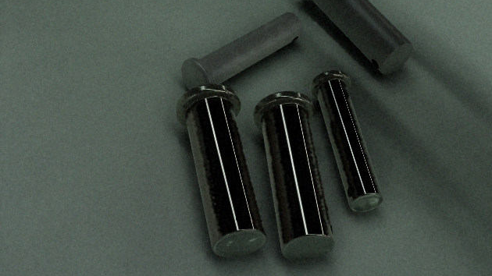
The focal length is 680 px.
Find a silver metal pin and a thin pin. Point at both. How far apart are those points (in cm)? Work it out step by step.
Silver metal pin: pixel (222, 196), depth: about 24.2 cm
Thin pin: pixel (225, 61), depth: about 29.5 cm
Gap in the image plane: about 5.4 cm
Depth gap = 29.5 - 24.2 = 5.3 cm
Straight-line distance = sqrt(gap in the image plane^2 + depth gap^2) = sqrt(5.4^2 + 5.3^2) = 7.6 cm
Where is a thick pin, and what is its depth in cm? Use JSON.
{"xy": [341, 8], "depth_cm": 32.8}
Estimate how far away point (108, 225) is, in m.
0.250
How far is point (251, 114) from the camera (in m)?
0.298
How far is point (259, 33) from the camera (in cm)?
31.0
